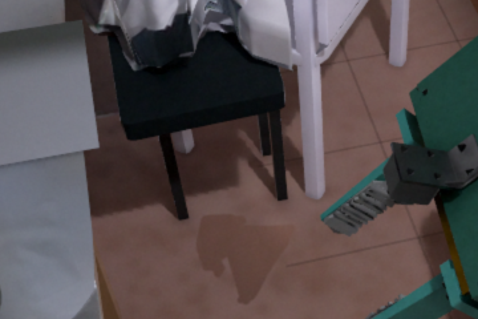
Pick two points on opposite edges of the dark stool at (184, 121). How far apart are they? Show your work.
Actual size ~ 25.6 cm
Endpoints: (123, 131), (283, 106)
Size in pixels = sqrt((283 - 123)**2 + (131 - 106)**2) = 162 px
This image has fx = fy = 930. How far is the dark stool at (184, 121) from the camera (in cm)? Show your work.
Depth = focal length * actual size / size in pixels = 930 * 25.6 / 162 = 147.0 cm
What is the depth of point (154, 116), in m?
1.46
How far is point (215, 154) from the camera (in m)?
1.98
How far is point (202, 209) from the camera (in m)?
1.89
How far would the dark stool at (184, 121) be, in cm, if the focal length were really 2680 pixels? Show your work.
Depth = focal length * actual size / size in pixels = 2680 * 25.6 / 162 = 423.5 cm
